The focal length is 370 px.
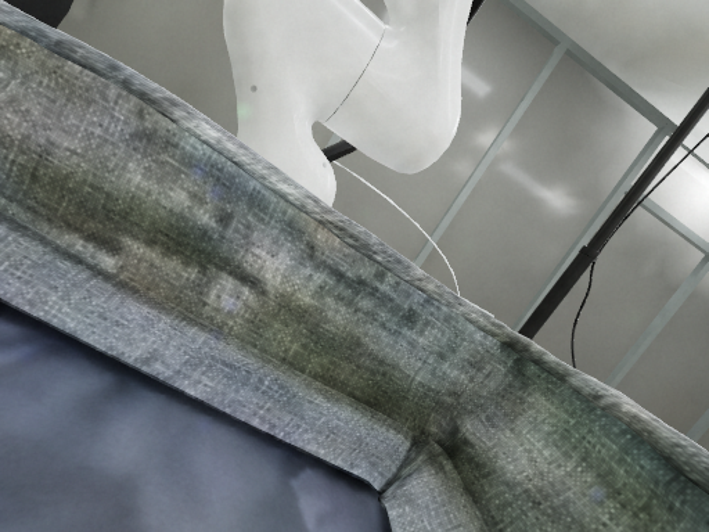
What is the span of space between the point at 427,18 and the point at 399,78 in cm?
5.5

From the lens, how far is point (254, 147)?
33.7 centimetres

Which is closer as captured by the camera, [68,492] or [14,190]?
[68,492]

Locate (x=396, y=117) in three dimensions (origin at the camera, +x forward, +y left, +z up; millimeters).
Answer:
(352, -40, 142)

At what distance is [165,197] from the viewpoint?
14.1cm

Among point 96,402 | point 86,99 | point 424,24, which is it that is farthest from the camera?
point 424,24

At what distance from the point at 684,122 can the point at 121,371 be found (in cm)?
68.2

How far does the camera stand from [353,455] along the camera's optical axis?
14.0 centimetres

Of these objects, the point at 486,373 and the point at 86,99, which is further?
the point at 486,373

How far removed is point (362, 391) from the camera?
0.17 metres

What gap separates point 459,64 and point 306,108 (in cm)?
15.7

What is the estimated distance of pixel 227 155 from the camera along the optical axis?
135 mm

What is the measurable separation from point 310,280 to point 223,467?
0.07 m

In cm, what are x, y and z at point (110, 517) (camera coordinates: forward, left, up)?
(8.2, 5.5, -5.6)

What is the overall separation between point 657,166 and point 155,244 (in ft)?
2.04

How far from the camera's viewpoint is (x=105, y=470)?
0.09 meters

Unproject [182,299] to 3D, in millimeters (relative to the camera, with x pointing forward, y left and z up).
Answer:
(154, 72, -14)

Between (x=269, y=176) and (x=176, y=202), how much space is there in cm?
3.8

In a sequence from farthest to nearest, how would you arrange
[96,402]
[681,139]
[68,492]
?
1. [681,139]
2. [96,402]
3. [68,492]

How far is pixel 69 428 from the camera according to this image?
0.316ft

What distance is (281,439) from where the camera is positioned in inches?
5.11

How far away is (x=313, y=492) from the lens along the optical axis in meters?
0.12
